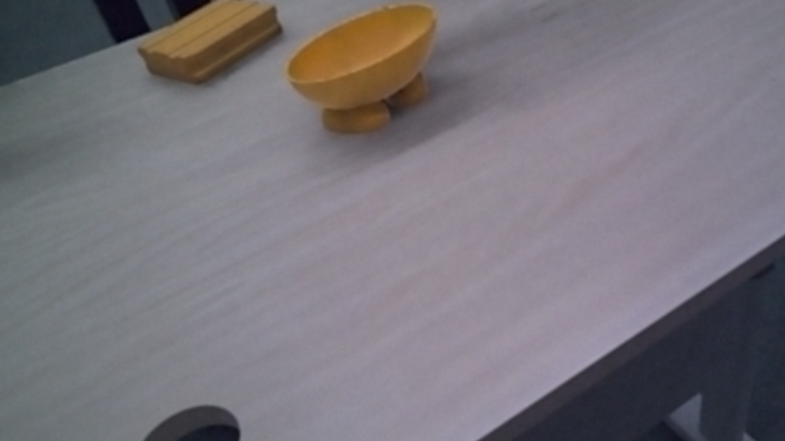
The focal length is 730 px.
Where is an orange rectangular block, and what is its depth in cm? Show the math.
Pixel: (189, 49)
Opposite edges: (152, 74), (274, 5)
Size in pixels = sqrt((274 - 152)^2 + (74 - 5)^2) = 140 px
Real size ≈ 12.3 cm
Depth = focal length * real size / size in pixels = 730 * 12.3 / 140 = 64.1 cm
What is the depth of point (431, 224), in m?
0.441
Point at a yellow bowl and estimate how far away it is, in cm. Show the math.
Pixel: (347, 50)
Opposite edges: (308, 101), (434, 38)
Size in pixels = sqrt((434 - 308)^2 + (101 - 38)^2) = 141 px
Real size ≈ 10.3 cm
Depth = focal length * real size / size in pixels = 730 * 10.3 / 141 = 53.3 cm
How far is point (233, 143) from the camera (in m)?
0.542
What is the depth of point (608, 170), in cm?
45.9
